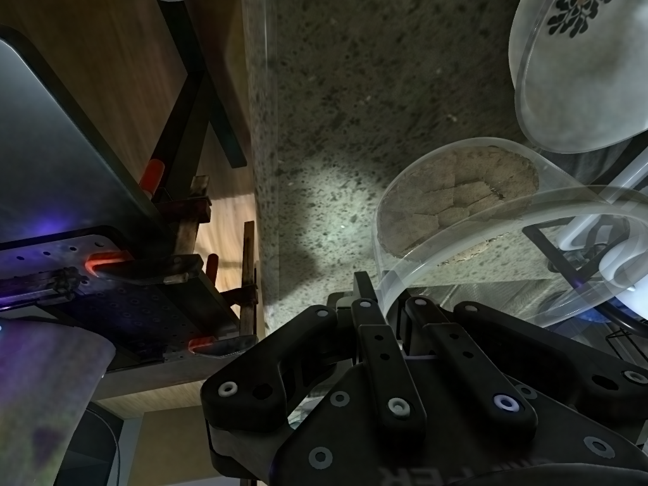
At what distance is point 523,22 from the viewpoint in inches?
6.31

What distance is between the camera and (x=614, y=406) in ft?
0.25

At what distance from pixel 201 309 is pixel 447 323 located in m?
0.39

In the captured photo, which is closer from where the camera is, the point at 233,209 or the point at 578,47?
the point at 578,47

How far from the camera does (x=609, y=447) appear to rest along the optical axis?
2.55 inches

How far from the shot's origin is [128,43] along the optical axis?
86.0 centimetres

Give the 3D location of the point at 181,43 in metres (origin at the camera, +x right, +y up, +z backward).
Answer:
(-0.394, 0.549, -0.803)

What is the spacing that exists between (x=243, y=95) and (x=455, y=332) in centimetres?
111.0

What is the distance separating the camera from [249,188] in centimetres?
129.6

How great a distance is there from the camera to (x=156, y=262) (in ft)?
0.97

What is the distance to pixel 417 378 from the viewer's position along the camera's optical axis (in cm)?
8.5

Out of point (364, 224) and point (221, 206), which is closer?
point (364, 224)

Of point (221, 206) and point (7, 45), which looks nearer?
point (7, 45)

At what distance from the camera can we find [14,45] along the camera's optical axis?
0.17 meters

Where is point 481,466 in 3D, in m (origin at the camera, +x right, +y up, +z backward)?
(0.033, -0.047, -0.061)

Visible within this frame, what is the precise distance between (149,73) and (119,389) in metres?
0.91

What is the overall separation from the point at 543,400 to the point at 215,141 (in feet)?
4.01
